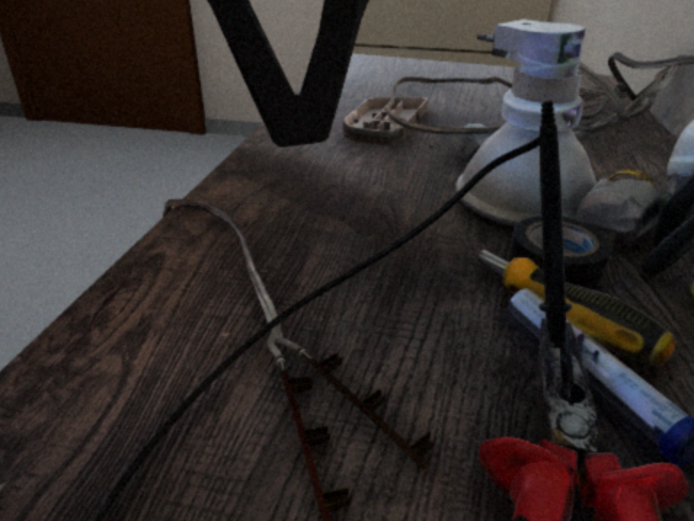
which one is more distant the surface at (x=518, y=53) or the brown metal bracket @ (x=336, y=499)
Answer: surface at (x=518, y=53)
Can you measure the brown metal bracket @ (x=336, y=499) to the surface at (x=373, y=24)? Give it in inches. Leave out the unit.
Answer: 47
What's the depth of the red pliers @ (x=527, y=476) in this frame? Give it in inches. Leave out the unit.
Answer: 6
